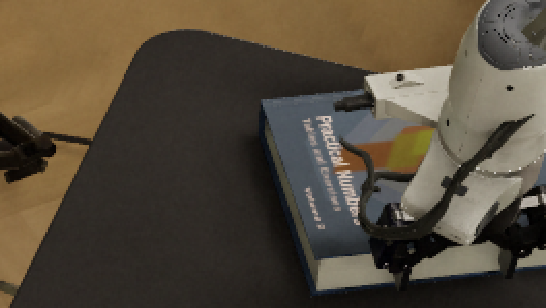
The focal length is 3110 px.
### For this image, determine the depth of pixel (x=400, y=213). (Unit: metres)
2.52 metres

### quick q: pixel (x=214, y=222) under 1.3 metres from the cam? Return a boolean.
False

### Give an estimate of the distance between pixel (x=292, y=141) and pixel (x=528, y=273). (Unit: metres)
0.23 metres

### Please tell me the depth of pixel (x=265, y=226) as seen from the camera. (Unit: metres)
2.66 metres

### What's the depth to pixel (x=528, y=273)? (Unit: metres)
2.64 metres

